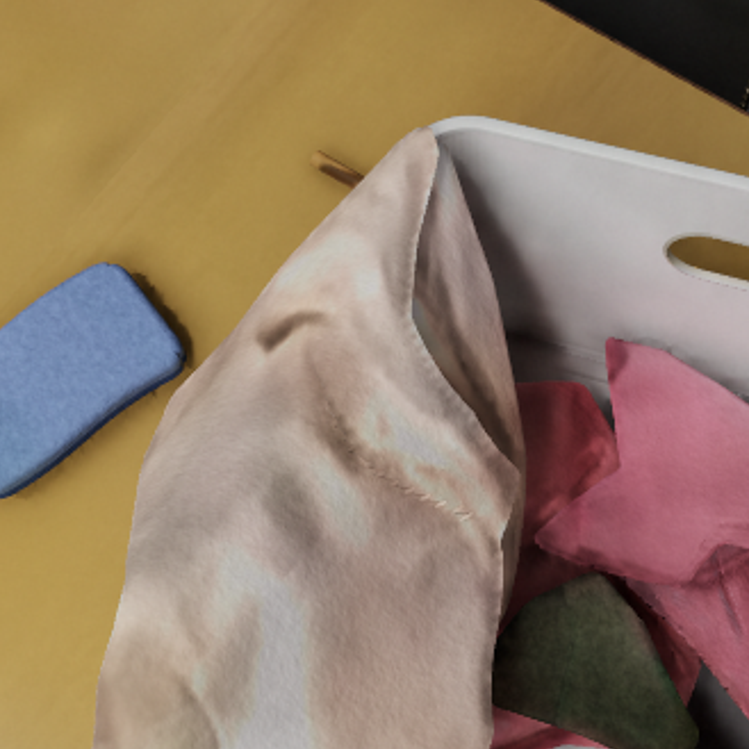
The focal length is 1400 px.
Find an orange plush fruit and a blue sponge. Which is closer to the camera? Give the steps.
Orange plush fruit: at (577, 663), depth ≈ 50.1 cm
Blue sponge: at (1, 401), depth ≈ 61.1 cm
Compare the depths: 50.1 < 61.1
Answer: orange plush fruit
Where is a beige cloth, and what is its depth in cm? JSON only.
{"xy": [404, 513], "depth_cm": 43.1}
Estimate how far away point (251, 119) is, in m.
0.672
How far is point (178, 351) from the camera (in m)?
0.616
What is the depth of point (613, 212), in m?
0.504
